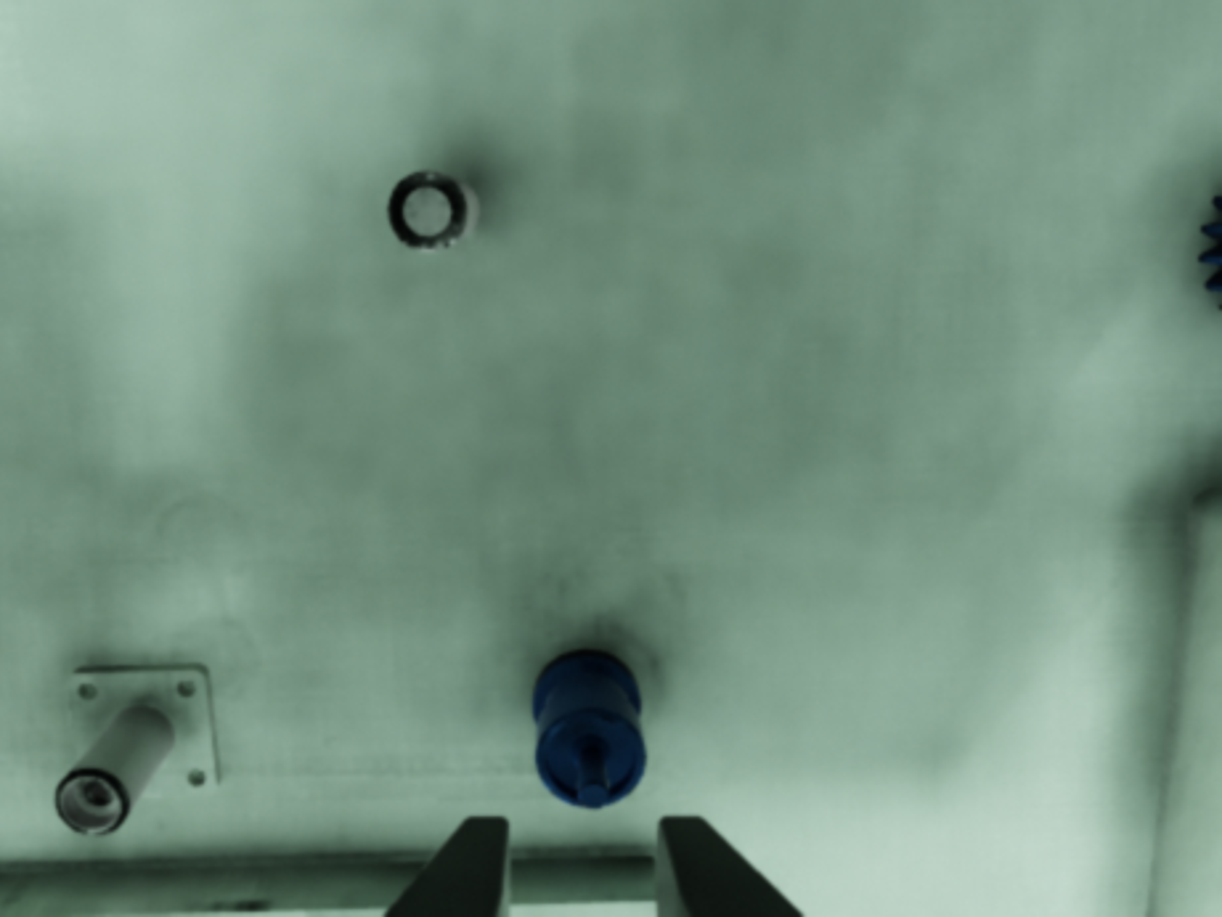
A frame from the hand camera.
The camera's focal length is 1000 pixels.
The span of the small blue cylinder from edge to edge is 0.5 in.
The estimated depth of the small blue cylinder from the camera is 4.3 in.
